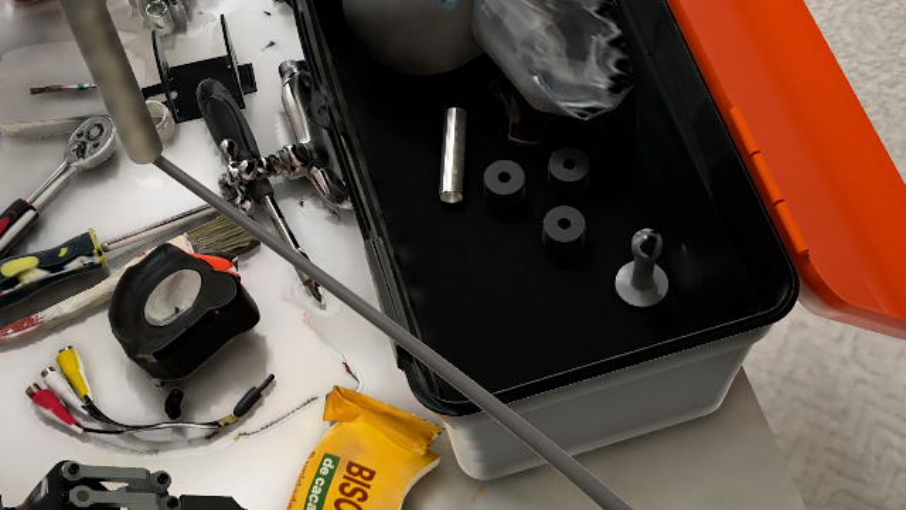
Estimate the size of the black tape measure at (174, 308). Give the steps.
Real span: about 9.0 cm
Opposite edges: (123, 348), (237, 262)
Span in pixels = sqrt((237 - 123)^2 + (348 - 262)^2) = 143 px
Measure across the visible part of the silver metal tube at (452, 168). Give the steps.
Real span: about 6.8 cm
Opposite edges: (450, 202), (456, 107)
Span in pixels = sqrt((456 - 450)^2 + (202 - 107)^2) = 95 px
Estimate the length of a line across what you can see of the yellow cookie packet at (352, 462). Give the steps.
Real span: about 6.4 cm
Opposite edges: (314, 448), (413, 484)
Span in pixels = sqrt((413 - 314)^2 + (484 - 448)^2) = 105 px
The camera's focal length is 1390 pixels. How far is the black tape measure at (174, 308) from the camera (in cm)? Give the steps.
Depth = focal length * real span / span in pixels = 1390 * 9.0 / 143 = 87.5 cm
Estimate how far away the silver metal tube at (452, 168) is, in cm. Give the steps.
Depth = focal length * real span / span in pixels = 1390 * 6.8 / 95 = 99.5 cm
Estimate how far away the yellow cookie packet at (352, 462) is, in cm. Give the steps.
Depth = focal length * real span / span in pixels = 1390 * 6.4 / 105 = 84.7 cm
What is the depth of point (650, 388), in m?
0.785
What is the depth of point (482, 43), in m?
0.918
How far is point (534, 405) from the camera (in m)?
0.741
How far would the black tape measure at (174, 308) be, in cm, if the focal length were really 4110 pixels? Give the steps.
Depth = focal length * real span / span in pixels = 4110 * 9.0 / 143 = 258.7 cm
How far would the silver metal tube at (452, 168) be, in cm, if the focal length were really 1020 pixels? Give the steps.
Depth = focal length * real span / span in pixels = 1020 * 6.8 / 95 = 73.0 cm
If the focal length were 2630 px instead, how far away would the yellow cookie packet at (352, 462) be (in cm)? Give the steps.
Depth = focal length * real span / span in pixels = 2630 * 6.4 / 105 = 160.3 cm
